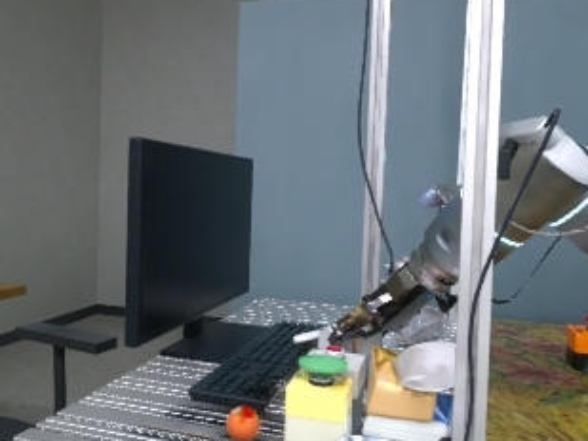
**Question:** Distance of the monitor at [210, 257] from the lens, in cm?
**Answer:** 112.2

**Question:** What's the range from the camera to the yellow-topped button box at [316, 436], in cm?
**Answer:** 65.6

**Question:** Which one is less deep in the scene, the point at [288, 348] or the orange ball at [238, 426]?
**Answer:** orange ball at [238, 426]

**Question:** the depth at the point at [335, 386], in cm?
**Answer:** 67.8

**Question:** what's the gap in depth from the point at [153, 208] to the point at [214, 173]
Use cm.
**Answer:** 23.9

